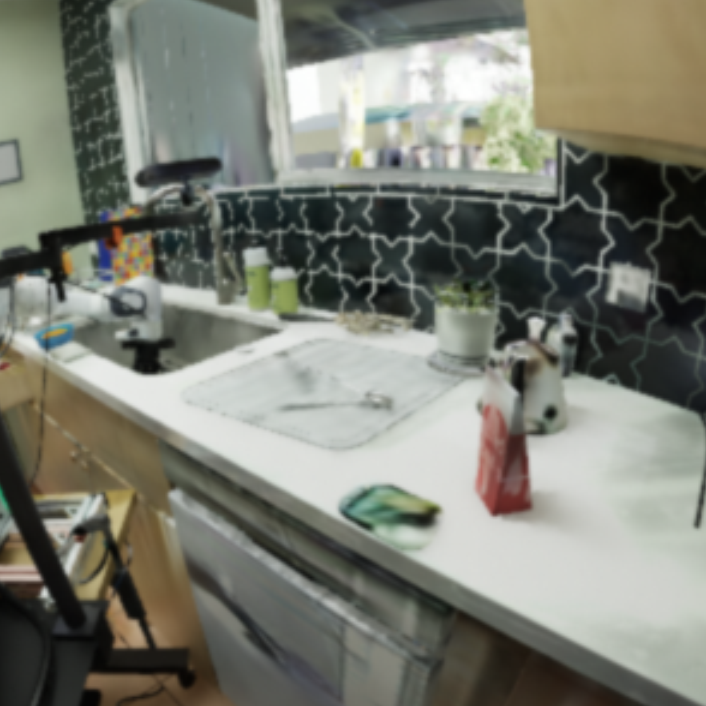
How far does the drying mat @ (411, 385) lie from the point of view of this shot? Roughly is fine. Write numbers in words. -> Eighty-eight centimetres
How far does the surface at (351, 214) lie from the point of view of this shot? Roughly is fine. Write numbers in words. -> One hundred twenty centimetres
How far does the surface at (447, 570) lie from the point of view of this shot? Roughly is fine. Write numbers in words. -> Forty-six centimetres
How far does the surface at (1, 603) lie from the point of view of this shot? Roughly is fine. Write numbers in words. -> Fifty-eight centimetres
